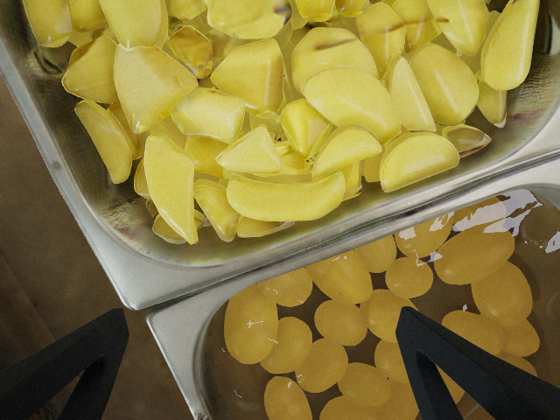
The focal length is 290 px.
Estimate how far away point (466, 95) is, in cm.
18.9
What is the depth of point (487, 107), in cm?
19.7
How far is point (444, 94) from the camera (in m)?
0.186
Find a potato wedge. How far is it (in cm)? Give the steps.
Location: (279, 196)
Opposite edges: (227, 199), (343, 194)
Span in the image = √((343 - 227)² + (199 - 194)²) = 116 px
True span ≈ 7.3 cm
Distance = focal length · true span / span in the image = 290 · 7.3 / 116 = 18.2 cm
